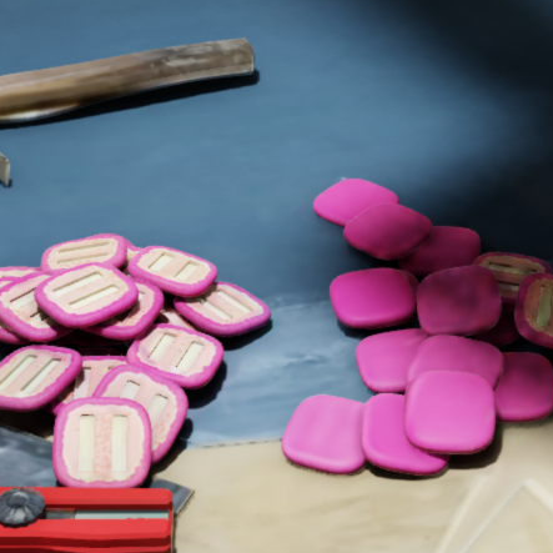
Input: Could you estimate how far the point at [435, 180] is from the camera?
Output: about 0.785 m
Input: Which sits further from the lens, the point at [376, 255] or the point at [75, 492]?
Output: the point at [376, 255]
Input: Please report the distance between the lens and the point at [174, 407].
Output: about 0.617 m
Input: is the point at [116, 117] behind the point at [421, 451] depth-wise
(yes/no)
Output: yes
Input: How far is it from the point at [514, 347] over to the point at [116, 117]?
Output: about 0.316 m
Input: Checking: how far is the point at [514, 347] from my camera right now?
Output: about 0.662 m
